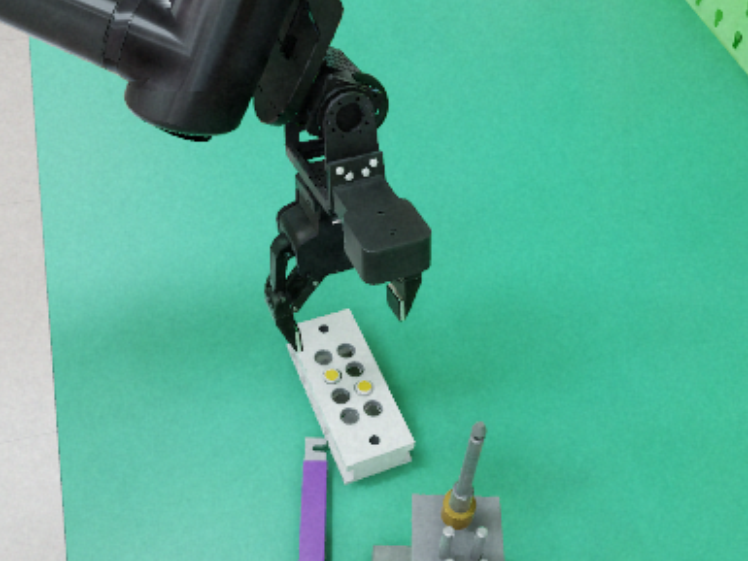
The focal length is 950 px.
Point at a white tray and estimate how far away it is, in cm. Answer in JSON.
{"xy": [342, 346], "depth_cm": 84.6}
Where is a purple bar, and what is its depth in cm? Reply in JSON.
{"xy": [315, 538], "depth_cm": 73.8}
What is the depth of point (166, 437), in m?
0.80
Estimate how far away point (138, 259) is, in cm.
92.5
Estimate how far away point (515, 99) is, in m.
1.15
